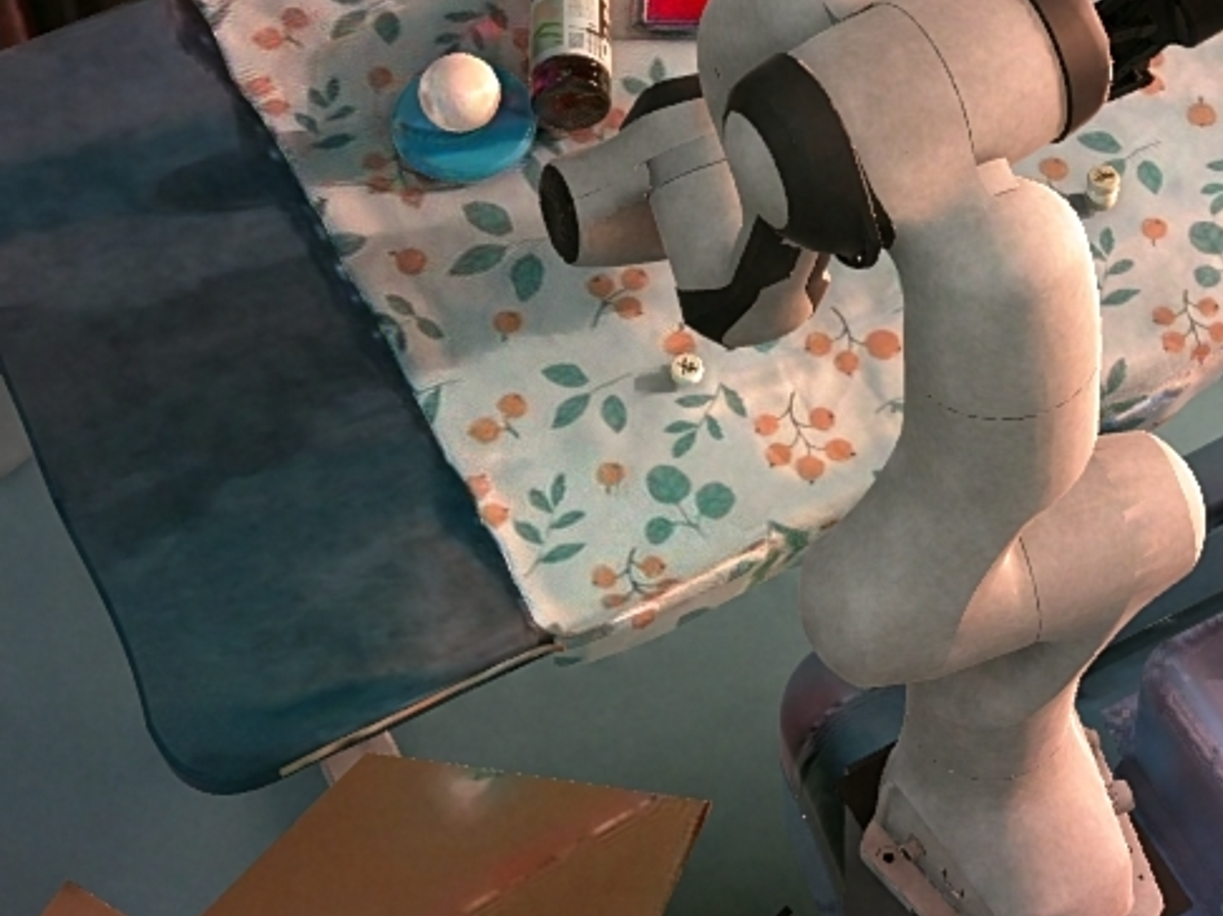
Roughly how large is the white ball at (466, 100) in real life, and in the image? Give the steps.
Real size: about 6.2 cm
Opposite edges: (431, 65), (487, 121)
Size in pixels = sqrt((487 - 431)^2 + (121 - 65)^2) = 79 px
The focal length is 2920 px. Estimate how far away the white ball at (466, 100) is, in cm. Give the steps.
Depth = focal length * real size / size in pixels = 2920 * 6.2 / 79 = 229.2 cm
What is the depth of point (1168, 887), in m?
2.015
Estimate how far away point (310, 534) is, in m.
2.153
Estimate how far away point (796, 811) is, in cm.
253.8
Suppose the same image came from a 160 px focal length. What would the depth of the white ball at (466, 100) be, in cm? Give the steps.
Depth = focal length * real size / size in pixels = 160 * 6.2 / 79 = 12.6 cm
